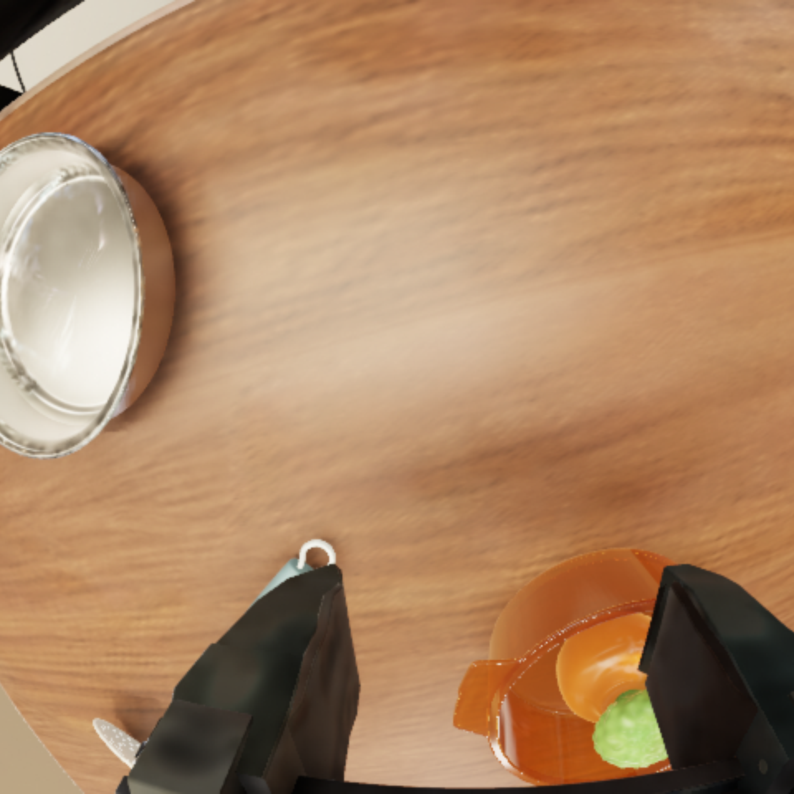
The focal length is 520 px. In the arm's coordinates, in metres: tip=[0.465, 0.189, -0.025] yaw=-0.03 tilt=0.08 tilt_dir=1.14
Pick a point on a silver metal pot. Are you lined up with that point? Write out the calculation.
Silver metal pot: at (28, 301)
Going straight down, the gripper lands at: (484, 486)
Offset right in the image ~ -0.160 m
Offset up in the image ~ 0.062 m
Image right, in the arm's axes = (cos(yaw), sin(yaw)) = (cos(-0.03), sin(-0.03)) = (1.000, -0.030)
Image up, in the arm's axes = (-sin(yaw), cos(yaw)) = (0.030, 1.000)
Move = offset right * image right + offset up * image up = -0.160 * (1.000, -0.030) + 0.062 * (0.030, 1.000) = (-0.158, 0.067) m
Target = tip + move = (0.465, 0.189) + (-0.158, 0.067) = (0.307, 0.256) m
Length of the move = sqrt((-0.158)**2 + 0.067**2) = 0.172 m
Lined up (within 0.02 m)? 0.172 >= 0.02, so no
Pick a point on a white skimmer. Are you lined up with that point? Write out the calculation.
White skimmer: at (116, 736)
Going straight down, the gripper lands at: (484, 486)
Offset right in the image ~ -0.164 m
Offset up in the image ~ -0.126 m
Image right, in the arm's axes = (cos(yaw), sin(yaw)) = (cos(-0.03), sin(-0.03)) = (1.000, -0.030)
Image up, in the arm's axes = (-sin(yaw), cos(yaw)) = (0.030, 1.000)
Move = offset right * image right + offset up * image up = -0.164 * (1.000, -0.030) + (-0.126) * (0.030, 1.000) = (-0.168, -0.121) m
Target = tip + move = (0.465, 0.189) + (-0.168, -0.121) = (0.297, 0.068) m
Length of the move = sqrt((-0.168)**2 + (-0.121)**2) = 0.207 m
Lined up (within 0.02 m)? 0.207 >= 0.02, so no
